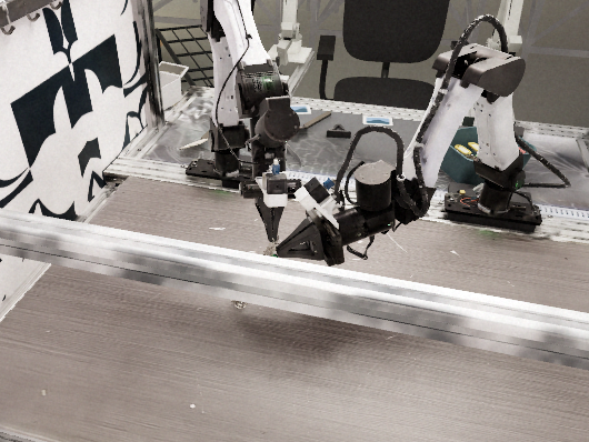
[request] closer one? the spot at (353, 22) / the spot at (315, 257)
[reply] spot at (315, 257)
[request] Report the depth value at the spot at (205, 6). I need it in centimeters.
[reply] 104.0
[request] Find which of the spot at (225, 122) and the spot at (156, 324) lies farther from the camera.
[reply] spot at (225, 122)
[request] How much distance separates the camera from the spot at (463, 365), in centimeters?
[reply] 89.0
